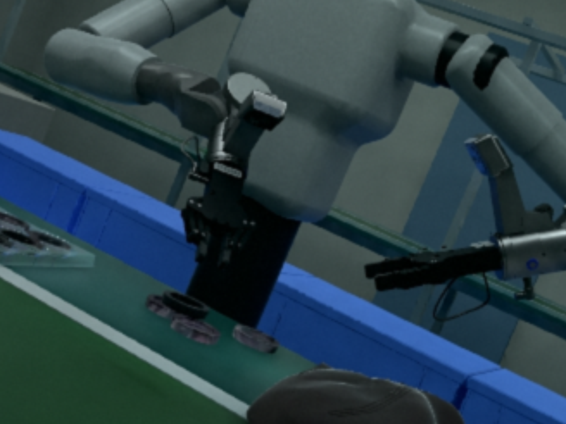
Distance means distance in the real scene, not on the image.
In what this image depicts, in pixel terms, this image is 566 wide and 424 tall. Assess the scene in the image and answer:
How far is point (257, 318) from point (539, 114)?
1.755 ft

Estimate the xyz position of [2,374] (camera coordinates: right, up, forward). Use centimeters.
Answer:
(-20.2, -11.8, 70.0)

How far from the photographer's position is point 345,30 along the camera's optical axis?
143.2cm

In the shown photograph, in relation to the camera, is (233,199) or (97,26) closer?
(233,199)

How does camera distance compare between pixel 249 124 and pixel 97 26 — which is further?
pixel 97 26

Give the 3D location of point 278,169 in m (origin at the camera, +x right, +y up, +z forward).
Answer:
(-0.007, 0.064, 1.476)

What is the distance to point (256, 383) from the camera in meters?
0.968

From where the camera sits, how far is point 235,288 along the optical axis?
151.3 centimetres

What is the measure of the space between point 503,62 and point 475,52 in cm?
4.5

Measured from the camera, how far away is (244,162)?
1.234 metres

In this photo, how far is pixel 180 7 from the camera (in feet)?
5.056

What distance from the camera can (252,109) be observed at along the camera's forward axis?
3.720 feet

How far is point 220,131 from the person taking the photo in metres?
1.254

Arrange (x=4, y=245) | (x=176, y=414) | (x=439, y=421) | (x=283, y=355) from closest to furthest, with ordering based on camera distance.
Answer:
1. (x=176, y=414)
2. (x=439, y=421)
3. (x=4, y=245)
4. (x=283, y=355)

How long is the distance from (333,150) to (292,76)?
129 millimetres

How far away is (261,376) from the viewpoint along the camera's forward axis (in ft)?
3.290

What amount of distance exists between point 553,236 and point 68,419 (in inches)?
25.66
